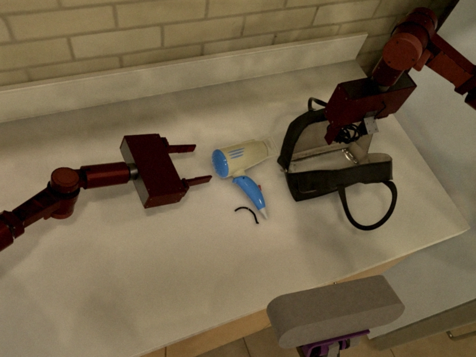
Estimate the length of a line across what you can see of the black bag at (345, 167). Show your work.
Actual span ≈ 28.4 cm
Endpoints: (283, 140), (396, 189)
Span in pixels = √((396 − 283)² + (189 − 140)²) = 123 px
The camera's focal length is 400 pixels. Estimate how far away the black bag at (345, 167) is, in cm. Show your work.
Distance from the camera = focal length × actual span ÷ span in pixels = 400 × 28.4 ÷ 123 = 92.4 cm
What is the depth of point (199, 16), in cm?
95.0
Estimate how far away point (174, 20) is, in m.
0.934
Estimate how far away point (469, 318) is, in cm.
118.4
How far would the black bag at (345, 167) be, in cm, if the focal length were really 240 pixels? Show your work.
Distance from the camera = focal length × actual span ÷ span in pixels = 240 × 28.4 ÷ 123 = 55.4 cm
